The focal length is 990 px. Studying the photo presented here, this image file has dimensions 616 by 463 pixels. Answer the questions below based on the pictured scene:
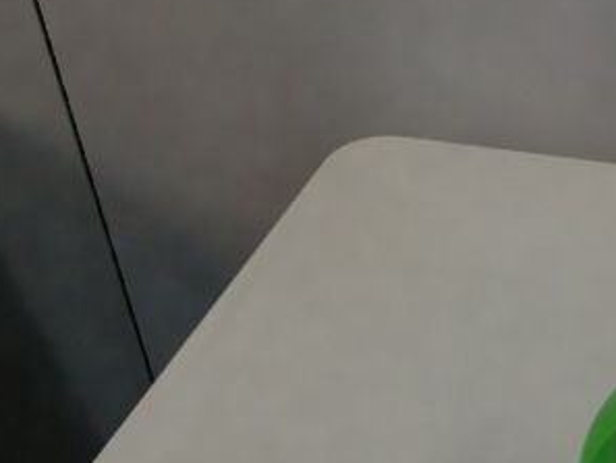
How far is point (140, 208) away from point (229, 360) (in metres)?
0.27

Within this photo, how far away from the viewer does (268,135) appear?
1.919 ft

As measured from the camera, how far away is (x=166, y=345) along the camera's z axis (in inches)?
28.63

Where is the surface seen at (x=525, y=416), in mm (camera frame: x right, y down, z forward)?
(81, 69, 361)

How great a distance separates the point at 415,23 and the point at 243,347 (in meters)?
0.19

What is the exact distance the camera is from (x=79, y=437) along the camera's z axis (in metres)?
0.84

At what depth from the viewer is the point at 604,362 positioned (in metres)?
0.38

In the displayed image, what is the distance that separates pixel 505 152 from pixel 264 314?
0.17m

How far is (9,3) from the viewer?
1.996ft

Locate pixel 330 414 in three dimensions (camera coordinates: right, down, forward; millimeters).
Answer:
(9, 69, 377)

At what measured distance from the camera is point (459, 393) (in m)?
0.38

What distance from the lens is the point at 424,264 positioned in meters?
0.45

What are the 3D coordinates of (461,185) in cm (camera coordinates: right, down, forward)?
(7.7, -2.3, 49.7)

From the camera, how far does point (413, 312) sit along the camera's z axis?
0.42m

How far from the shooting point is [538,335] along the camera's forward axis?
39.8 centimetres
